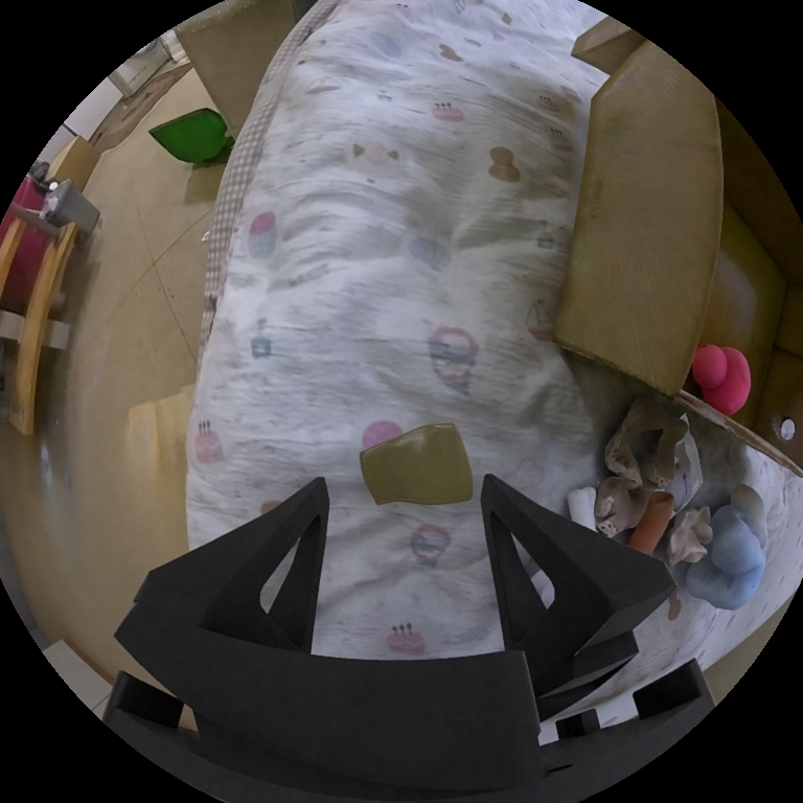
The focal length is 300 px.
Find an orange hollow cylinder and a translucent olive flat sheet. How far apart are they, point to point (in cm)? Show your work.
Orange hollow cylinder: pixel (659, 519), depth ~ 12.3 cm
Translucent olive flat sheet: pixel (421, 478), depth ~ 13.0 cm
Difference across the image ~ 14.8 cm
Depth difference = 13.0 - 12.3 = 0.7 cm
Straight-line distance = sqrt(difference across the image**2 + depth difference**2) = sqrt(14.8**2 + 0.7**2) = 14.8 cm
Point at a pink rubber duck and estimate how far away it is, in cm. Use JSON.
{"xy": [730, 392], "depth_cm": 11.3}
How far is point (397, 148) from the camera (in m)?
0.130
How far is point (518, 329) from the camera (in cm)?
13.6
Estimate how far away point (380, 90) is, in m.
0.125
